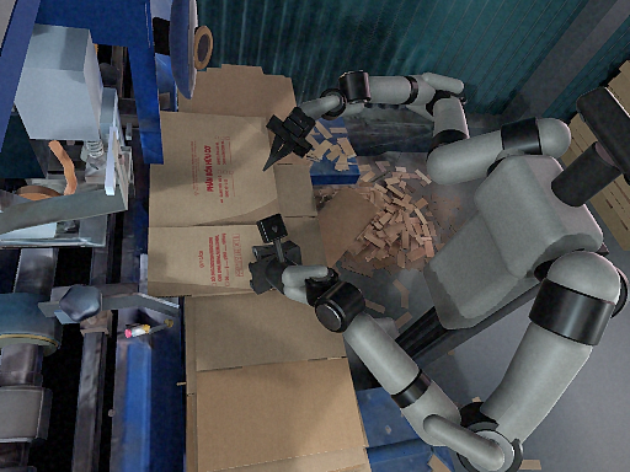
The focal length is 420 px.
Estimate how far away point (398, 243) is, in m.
2.252
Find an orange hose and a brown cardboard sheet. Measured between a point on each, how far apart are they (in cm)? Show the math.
Orange hose: at (65, 161), depth ≈ 58.5 cm
Brown cardboard sheet: at (266, 330), depth ≈ 77.4 cm
Gap in the image plane ≈ 38.0 cm
Depth gap = 77.4 - 58.5 = 18.9 cm
Straight-line distance = sqrt(gap in the image plane^2 + depth gap^2) = sqrt(38.0^2 + 18.9^2) = 42.4 cm
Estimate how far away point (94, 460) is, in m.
0.620
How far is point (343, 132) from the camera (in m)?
2.118
